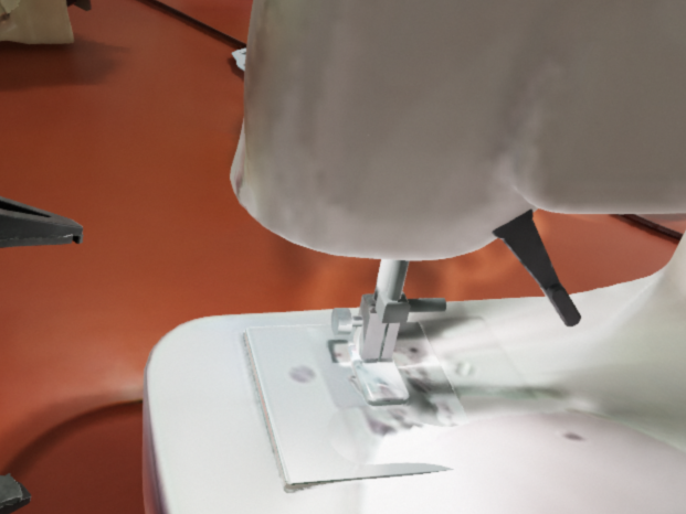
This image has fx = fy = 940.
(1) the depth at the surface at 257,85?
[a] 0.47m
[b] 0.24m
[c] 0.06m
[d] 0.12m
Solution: [b]
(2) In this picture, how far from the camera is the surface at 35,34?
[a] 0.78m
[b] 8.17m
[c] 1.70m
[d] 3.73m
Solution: [a]
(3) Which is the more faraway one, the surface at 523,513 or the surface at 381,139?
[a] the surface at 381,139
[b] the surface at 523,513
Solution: [b]
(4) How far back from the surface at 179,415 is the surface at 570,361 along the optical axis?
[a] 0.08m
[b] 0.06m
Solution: [b]
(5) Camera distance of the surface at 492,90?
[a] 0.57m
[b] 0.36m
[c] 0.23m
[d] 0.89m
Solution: [c]
